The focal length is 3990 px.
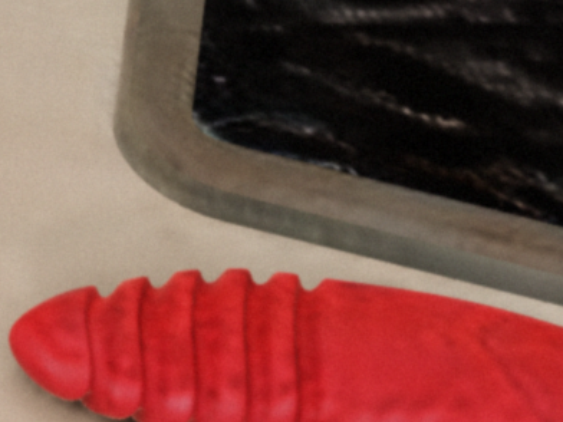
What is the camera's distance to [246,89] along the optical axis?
0.45 metres

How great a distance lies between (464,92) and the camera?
0.46 metres

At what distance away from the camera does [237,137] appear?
0.44m

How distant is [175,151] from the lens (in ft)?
1.42

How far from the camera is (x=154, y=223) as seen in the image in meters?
0.43

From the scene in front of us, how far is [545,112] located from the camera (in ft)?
1.50

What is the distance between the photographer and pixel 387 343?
0.40m

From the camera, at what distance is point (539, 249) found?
1.433 ft

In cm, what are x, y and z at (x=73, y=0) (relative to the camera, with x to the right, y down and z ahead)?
(-2.4, -2.4, 45.6)

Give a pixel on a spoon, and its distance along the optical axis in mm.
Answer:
(295, 353), 396 mm

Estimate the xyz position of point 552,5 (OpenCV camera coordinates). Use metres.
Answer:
(0.032, -0.025, 0.475)
